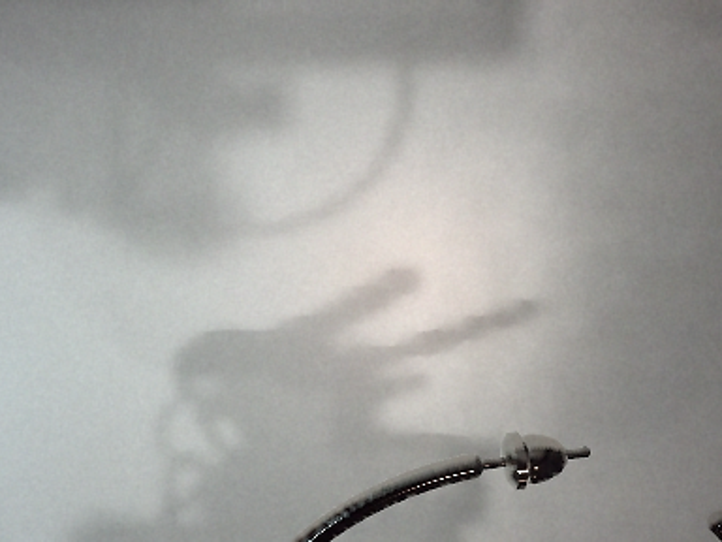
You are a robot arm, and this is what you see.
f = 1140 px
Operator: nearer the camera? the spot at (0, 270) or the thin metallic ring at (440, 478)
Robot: The thin metallic ring at (440, 478) is nearer.
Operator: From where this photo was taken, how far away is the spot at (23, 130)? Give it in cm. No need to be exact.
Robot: 20 cm from the camera.
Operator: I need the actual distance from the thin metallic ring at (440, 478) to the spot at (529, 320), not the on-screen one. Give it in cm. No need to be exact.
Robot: About 15 cm, straight-line.
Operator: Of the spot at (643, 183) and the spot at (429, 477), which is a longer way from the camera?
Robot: The spot at (643, 183).
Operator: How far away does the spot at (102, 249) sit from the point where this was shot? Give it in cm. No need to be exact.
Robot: The depth is 22 cm.
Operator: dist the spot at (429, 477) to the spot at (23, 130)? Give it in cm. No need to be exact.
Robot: Around 13 cm.
